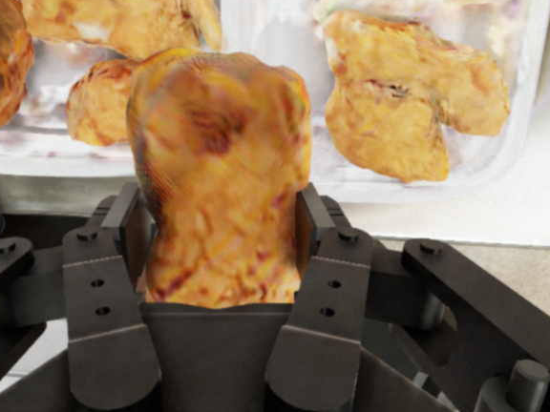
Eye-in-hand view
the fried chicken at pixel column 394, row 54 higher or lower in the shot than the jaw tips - higher
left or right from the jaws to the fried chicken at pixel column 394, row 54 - right
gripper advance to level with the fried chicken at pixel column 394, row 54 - 13.3 cm
